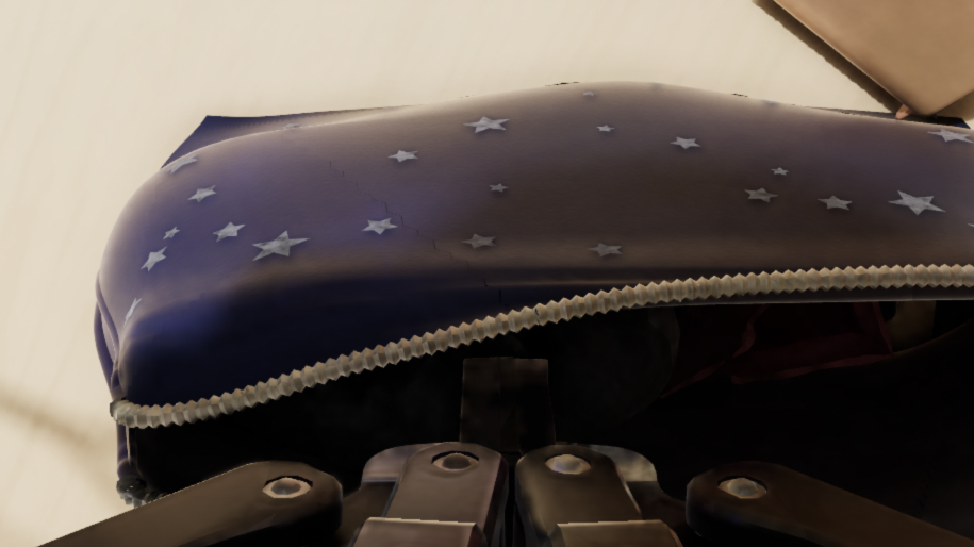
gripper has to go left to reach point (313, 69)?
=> Yes
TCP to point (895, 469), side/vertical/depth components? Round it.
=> 3 in right, then 1 in down, then 2 in forward
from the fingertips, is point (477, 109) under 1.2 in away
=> No
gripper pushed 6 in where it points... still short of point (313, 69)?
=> No
